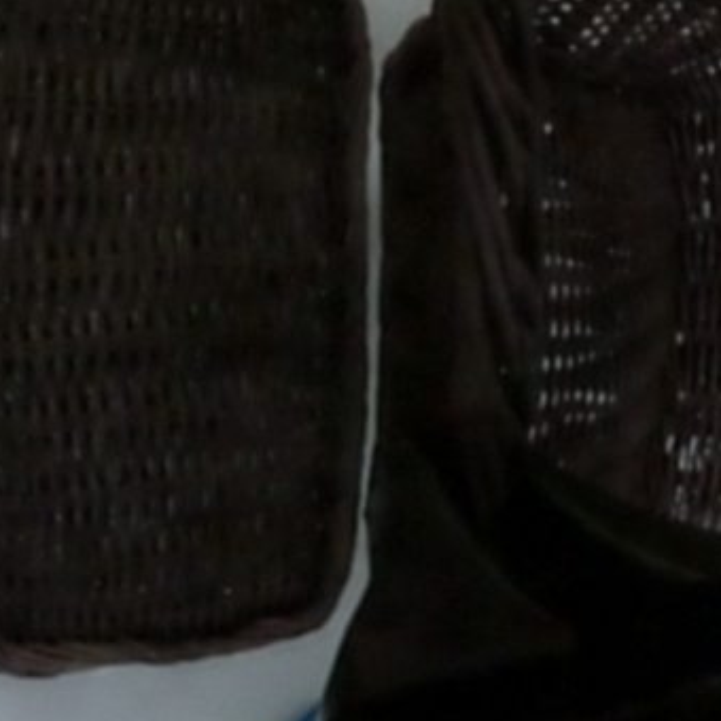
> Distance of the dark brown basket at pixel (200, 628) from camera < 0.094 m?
No
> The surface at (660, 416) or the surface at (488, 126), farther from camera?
The surface at (660, 416)
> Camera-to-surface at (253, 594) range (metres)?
Around 0.202 m
